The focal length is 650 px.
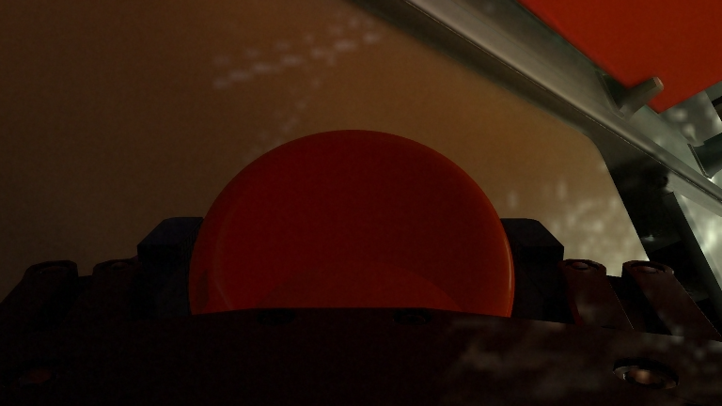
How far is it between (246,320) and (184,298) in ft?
0.145

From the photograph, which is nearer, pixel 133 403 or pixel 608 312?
pixel 133 403

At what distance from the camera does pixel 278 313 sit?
0.079 meters

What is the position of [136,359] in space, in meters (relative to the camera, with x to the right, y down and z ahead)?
(-0.023, 0.016, 0.067)

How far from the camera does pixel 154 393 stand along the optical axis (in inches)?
2.38

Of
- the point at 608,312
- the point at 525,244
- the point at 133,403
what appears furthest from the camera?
the point at 525,244

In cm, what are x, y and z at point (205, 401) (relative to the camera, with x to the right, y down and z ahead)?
(-1.4, 1.8, 5.9)

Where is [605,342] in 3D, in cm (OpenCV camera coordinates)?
(2.7, 1.5, 7.0)

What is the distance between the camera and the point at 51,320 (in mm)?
102

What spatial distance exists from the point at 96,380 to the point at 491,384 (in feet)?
0.125

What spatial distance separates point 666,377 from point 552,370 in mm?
12

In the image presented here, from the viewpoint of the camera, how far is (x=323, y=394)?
60 millimetres

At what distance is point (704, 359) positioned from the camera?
0.219 ft

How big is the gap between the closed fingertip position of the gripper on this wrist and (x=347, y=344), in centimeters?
6.0

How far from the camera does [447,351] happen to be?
0.069 meters

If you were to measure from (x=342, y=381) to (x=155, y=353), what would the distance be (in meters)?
0.020

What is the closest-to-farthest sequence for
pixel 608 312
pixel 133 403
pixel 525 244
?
pixel 133 403 → pixel 608 312 → pixel 525 244

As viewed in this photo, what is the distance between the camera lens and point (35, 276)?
9.9 cm

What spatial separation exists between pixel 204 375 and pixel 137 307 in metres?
0.040

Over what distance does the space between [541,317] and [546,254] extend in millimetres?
16

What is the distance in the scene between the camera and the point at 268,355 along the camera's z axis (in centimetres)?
6.8

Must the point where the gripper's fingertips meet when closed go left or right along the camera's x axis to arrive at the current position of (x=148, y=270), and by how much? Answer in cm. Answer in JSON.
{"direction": "left", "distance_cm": 3.4}

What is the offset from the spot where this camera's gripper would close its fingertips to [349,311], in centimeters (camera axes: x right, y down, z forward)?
(0.1, 0.1, -5.2)

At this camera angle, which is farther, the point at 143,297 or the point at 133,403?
the point at 143,297

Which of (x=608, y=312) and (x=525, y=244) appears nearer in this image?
(x=608, y=312)

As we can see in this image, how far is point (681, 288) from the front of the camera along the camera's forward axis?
0.095 m
